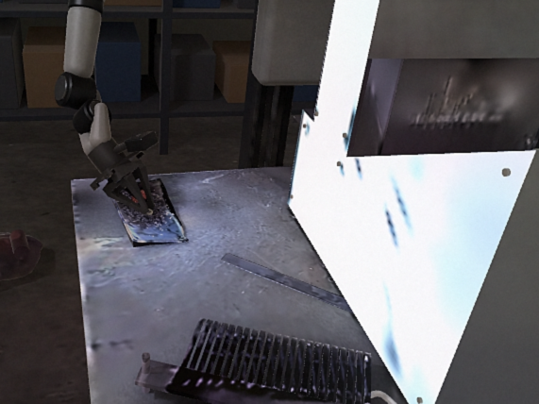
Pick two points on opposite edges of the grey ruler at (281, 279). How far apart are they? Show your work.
Actual span ≈ 21.7 cm
Edges: (223, 256), (350, 306)
Span in the image = √((350 − 223)² + (306 − 256)²) = 136 px
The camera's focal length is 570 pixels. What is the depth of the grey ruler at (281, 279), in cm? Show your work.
Depth = focal length × actual span ÷ span in the image = 570 × 21.7 ÷ 136 = 90.9 cm
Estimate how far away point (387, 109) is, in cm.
84.2
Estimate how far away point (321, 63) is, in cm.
129.4
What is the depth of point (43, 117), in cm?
283.1
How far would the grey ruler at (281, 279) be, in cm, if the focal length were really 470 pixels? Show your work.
Depth = focal length × actual span ÷ span in the image = 470 × 21.7 ÷ 136 = 75.0 cm
